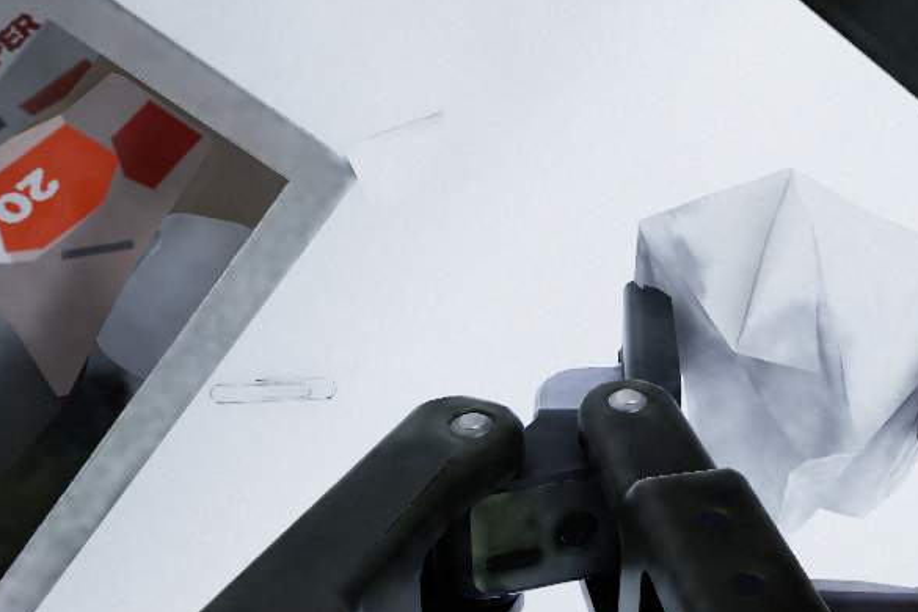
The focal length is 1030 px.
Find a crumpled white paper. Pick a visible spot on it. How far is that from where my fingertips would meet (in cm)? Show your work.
Where the fingertips would meet: pixel (784, 332), depth: about 17.1 cm
Crumpled white paper: pixel (826, 352), depth: about 13.7 cm
Ahead = object depth - fingertip depth = 13.7 - 17.1 = -3.4 cm
Right of the fingertips: about 0.0 cm
Down from the fingertips: about 0.0 cm
Distance = sqrt(ahead^2 + right^2 + down^2) = sqrt((-3.4)^2 + 0.0^2 + 0.0^2) = 3.4 cm
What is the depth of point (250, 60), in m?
0.33
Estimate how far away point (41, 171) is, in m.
0.59
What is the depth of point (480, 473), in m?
0.11
